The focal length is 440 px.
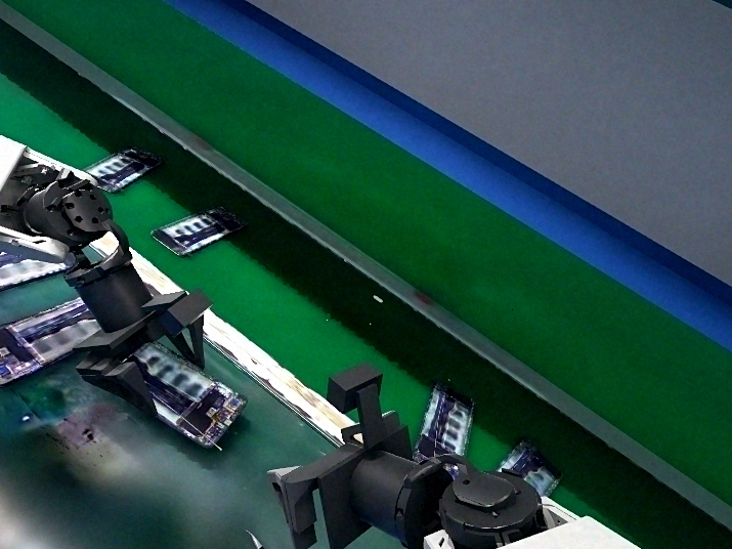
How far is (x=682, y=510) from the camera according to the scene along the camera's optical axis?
712 mm

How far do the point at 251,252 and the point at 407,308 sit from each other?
0.315m

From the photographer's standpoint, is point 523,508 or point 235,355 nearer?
point 523,508

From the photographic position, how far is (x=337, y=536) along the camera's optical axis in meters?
0.350

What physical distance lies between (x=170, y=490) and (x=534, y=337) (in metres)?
0.743

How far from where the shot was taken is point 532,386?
2.639 feet

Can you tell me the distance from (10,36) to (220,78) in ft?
1.639

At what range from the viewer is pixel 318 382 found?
0.643 m

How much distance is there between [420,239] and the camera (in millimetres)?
1069

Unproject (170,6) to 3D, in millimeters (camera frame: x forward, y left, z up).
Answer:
(1714, 756, 1038)

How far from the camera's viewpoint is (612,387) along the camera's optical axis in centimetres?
89.8

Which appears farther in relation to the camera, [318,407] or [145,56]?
[145,56]

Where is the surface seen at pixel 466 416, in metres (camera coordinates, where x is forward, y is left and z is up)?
(0.691, -0.161, -0.227)

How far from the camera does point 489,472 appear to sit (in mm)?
312

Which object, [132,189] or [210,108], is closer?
[132,189]

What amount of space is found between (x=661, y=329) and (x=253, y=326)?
1123 mm

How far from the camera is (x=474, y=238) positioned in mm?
1184

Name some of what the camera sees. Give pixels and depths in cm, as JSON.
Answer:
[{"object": "rectangular electronic assembly", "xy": [196, 229], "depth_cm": 79.0}]
